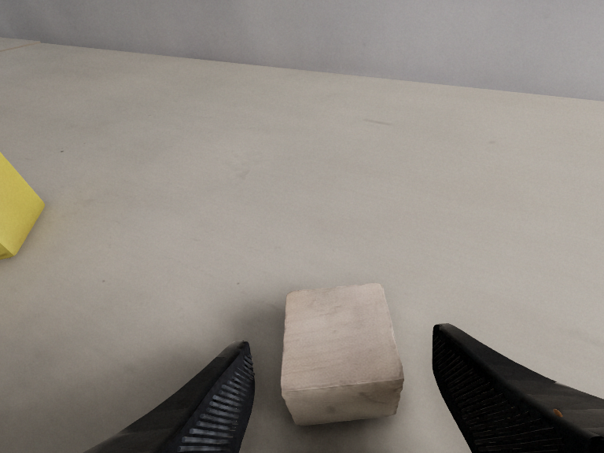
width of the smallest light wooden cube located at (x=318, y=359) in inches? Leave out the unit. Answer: 1.6
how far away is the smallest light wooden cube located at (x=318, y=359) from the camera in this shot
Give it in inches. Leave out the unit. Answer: 4.1
